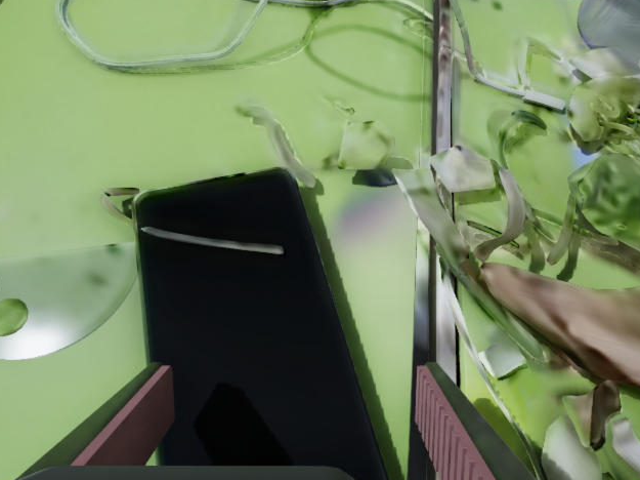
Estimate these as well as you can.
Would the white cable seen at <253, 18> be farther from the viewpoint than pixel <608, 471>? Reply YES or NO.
YES
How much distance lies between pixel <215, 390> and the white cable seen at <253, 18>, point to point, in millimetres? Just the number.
209
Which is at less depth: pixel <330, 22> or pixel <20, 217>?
pixel <20, 217>
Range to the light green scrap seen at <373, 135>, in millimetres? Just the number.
192
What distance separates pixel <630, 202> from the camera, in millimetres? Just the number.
178
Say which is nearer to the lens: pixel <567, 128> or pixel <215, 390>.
pixel <215, 390>
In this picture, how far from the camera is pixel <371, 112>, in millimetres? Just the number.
230
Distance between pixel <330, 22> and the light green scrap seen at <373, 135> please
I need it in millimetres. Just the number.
129
